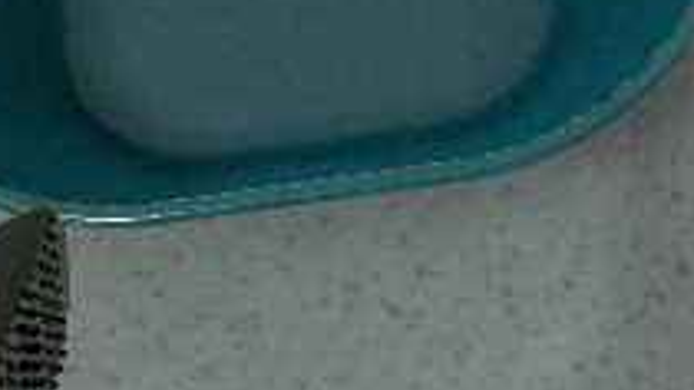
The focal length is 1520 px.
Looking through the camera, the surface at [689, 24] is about thirty-two centimetres away.
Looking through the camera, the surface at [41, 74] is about forty-one centimetres away.
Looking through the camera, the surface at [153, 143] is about forty-two centimetres away.
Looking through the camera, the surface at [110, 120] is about forty-two centimetres away.
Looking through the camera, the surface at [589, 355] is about thirty-nine centimetres away.
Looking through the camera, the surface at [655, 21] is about thirty-four centimetres away.
